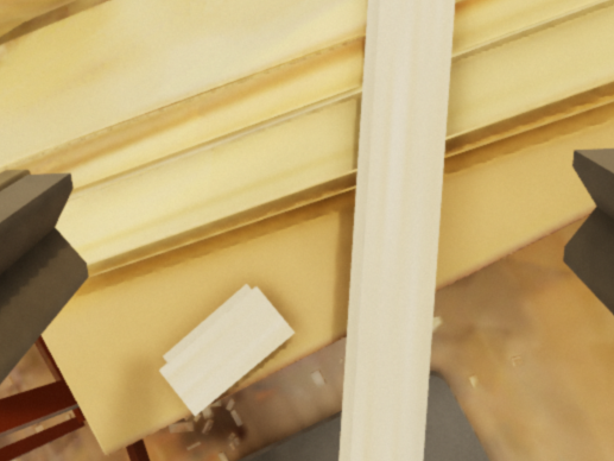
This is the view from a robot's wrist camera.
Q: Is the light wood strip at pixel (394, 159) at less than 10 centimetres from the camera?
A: No.
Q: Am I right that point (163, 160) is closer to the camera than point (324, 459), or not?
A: Yes.
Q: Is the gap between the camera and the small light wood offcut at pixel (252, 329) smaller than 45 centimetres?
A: Yes.
